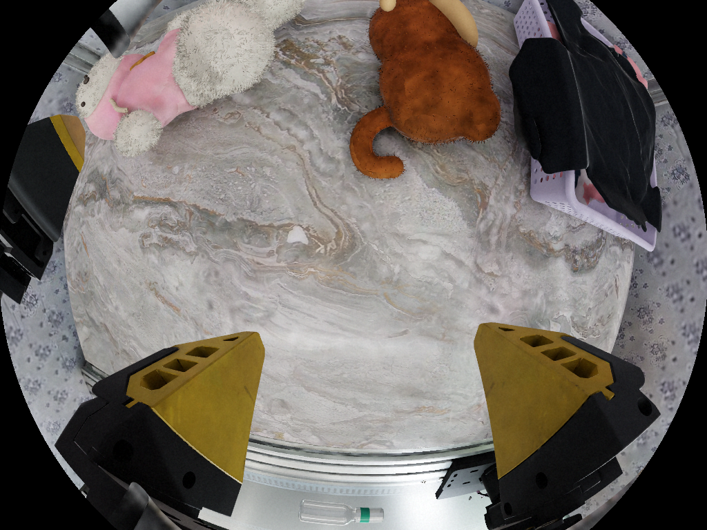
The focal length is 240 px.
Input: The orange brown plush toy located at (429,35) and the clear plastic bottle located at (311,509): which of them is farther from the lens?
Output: the clear plastic bottle
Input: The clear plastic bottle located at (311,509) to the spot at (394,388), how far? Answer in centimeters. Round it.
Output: Close to 31 cm.
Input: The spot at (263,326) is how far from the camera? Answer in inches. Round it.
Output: The depth is 10 in.
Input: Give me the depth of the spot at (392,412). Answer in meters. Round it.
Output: Roughly 0.27 m.
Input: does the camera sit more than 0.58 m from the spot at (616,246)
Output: no
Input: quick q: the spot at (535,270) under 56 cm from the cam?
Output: yes
